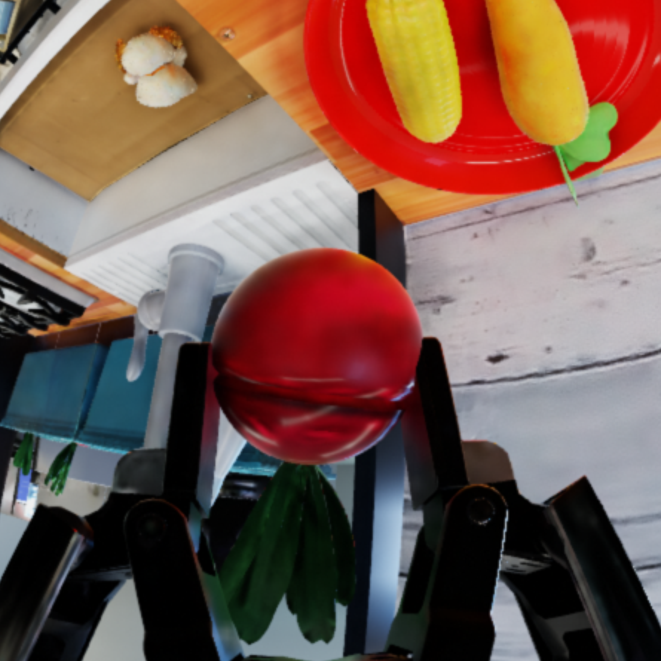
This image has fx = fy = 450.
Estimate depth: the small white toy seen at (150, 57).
24.1 centimetres
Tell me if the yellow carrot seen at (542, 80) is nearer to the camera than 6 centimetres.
nope
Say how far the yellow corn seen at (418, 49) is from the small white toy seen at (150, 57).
19.6 centimetres
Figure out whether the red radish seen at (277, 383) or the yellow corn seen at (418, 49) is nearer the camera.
the red radish
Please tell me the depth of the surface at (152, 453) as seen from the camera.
8.7 centimetres
